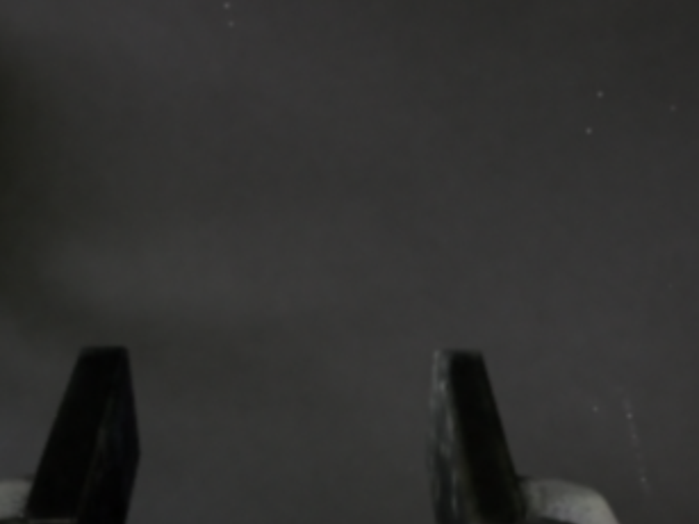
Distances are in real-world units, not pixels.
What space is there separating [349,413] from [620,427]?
0.215 feet

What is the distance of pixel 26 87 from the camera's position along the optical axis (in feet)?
0.866

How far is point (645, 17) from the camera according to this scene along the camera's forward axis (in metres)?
0.241

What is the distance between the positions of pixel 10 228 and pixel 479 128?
12.8 cm

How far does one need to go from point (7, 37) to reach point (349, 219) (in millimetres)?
108

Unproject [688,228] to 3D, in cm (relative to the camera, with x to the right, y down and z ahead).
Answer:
(8.1, -0.8, 23.7)

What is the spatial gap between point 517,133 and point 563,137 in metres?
0.011

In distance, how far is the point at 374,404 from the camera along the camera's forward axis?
0.246 meters

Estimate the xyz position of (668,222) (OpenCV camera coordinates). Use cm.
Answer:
(7.6, -0.9, 23.8)

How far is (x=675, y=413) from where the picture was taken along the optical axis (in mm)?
235

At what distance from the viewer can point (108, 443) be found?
0.129 metres

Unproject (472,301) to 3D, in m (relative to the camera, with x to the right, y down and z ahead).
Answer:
(0.030, 0.010, 0.244)

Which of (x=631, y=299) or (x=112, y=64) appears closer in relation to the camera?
(x=631, y=299)

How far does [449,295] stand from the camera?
244 millimetres

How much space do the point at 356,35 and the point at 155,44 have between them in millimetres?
54

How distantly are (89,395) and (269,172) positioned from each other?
0.128 m

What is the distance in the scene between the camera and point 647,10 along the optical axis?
0.241 metres

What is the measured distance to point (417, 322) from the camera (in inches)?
9.65

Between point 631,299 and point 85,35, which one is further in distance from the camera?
point 85,35

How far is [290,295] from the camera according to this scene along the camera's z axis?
25.0 centimetres
